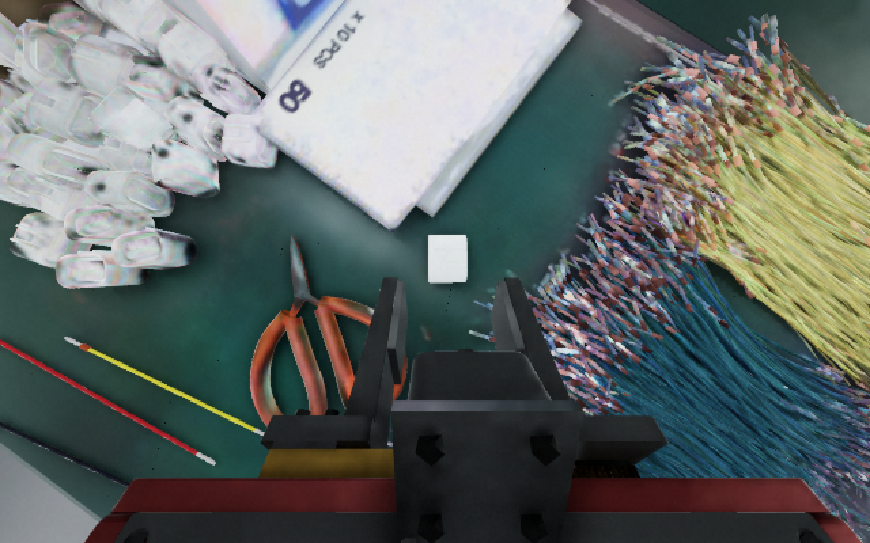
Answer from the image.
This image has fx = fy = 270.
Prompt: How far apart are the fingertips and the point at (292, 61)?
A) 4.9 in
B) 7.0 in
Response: B

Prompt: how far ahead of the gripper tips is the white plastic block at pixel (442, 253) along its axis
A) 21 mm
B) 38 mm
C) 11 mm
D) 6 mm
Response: B

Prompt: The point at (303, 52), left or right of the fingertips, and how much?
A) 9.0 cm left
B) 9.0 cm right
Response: A

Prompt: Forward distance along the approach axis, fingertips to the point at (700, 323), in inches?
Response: 0.3 in

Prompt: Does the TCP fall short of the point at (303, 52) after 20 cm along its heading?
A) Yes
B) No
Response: B

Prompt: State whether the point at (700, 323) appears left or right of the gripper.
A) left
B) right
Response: B

